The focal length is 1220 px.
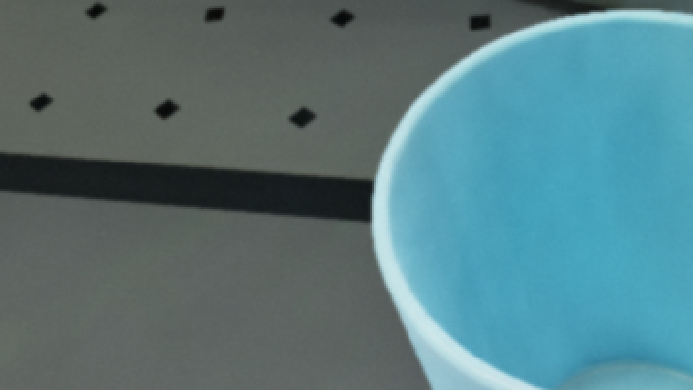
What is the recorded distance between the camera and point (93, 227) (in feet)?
0.704

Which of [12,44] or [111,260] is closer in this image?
[111,260]

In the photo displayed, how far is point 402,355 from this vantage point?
18.4 cm

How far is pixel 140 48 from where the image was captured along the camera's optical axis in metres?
0.228

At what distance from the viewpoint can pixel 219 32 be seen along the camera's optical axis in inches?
8.91

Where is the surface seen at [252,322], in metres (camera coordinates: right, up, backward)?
(-0.015, -0.020, -0.194)

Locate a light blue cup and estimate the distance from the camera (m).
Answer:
(615, 197), 0.150 m

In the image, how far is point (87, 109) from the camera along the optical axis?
219 mm

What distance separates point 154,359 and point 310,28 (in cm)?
6.7

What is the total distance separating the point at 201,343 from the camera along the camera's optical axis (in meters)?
0.193

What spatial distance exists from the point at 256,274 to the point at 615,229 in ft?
0.220

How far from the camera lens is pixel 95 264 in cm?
20.9

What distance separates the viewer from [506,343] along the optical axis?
6.29 inches

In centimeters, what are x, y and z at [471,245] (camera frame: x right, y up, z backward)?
(1.5, -0.6, -14.5)

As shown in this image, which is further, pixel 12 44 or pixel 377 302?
pixel 12 44

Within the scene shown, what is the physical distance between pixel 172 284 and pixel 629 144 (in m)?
0.087

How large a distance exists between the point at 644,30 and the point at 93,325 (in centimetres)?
10.7
